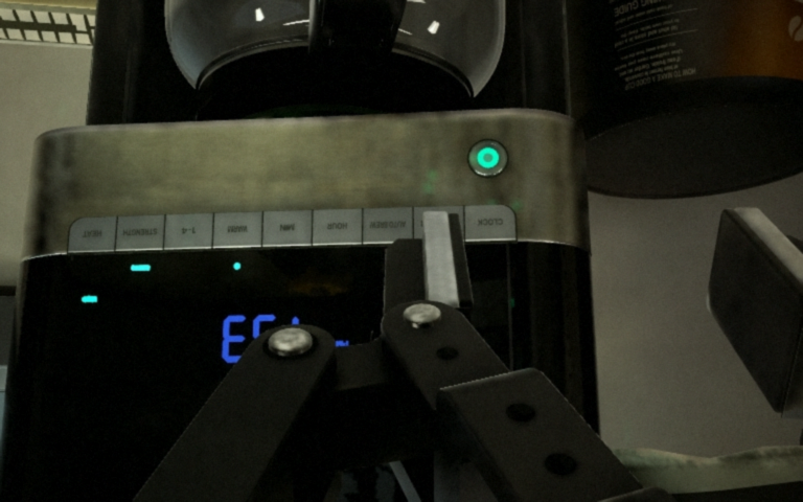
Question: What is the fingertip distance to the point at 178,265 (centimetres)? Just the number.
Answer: 15.3

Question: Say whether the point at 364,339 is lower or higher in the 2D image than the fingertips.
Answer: lower

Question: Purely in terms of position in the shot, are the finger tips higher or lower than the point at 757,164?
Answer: lower

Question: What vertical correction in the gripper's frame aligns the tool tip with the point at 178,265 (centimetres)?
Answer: down 5.3

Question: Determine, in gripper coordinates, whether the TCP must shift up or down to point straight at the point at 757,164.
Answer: down

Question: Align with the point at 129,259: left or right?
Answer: left

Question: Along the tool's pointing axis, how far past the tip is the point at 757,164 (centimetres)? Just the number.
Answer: 33.8

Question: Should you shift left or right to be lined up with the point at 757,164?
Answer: right

